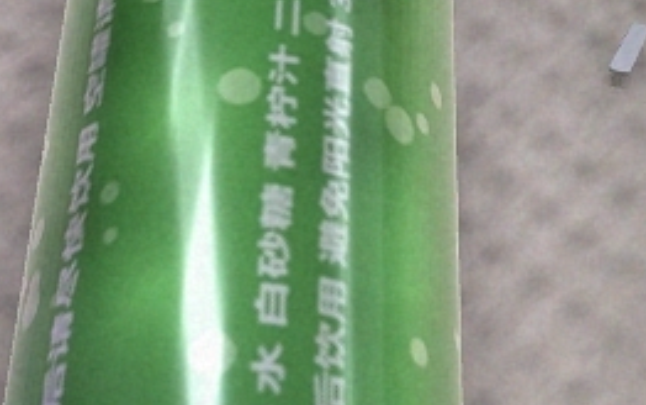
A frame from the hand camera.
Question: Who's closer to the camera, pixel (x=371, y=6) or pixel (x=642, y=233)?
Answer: pixel (x=371, y=6)

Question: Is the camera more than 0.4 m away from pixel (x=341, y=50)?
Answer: no

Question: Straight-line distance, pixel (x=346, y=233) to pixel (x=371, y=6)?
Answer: around 0.034 m

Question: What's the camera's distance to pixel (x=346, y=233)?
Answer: around 0.147 m

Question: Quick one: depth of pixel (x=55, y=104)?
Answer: around 0.170 m

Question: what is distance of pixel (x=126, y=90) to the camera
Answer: around 0.157 m

